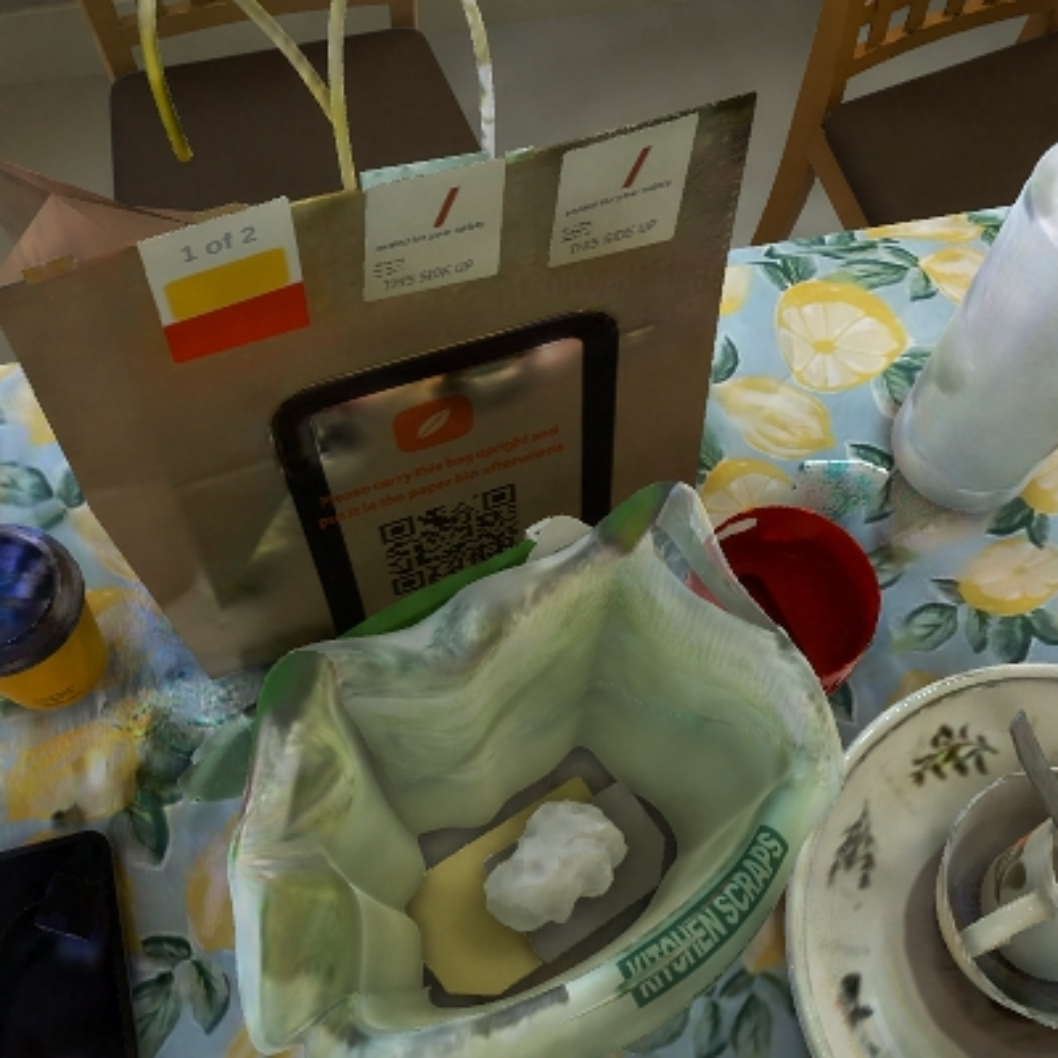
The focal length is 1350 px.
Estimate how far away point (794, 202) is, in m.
1.638
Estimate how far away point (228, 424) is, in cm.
65.6
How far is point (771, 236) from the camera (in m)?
1.725
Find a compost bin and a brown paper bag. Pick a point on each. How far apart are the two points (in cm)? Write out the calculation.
Compost bin: pixel (689, 657), depth ~ 67.2 cm
Brown paper bag: pixel (403, 427), depth ~ 71.3 cm
Offset in the image plane ~ 19.0 cm
Depth offset = 71.3 - 67.2 = 4.1 cm
Total distance = sqrt(offset in the image plane**2 + depth offset**2) = sqrt(19.0**2 + 4.1**2) = 19.4 cm
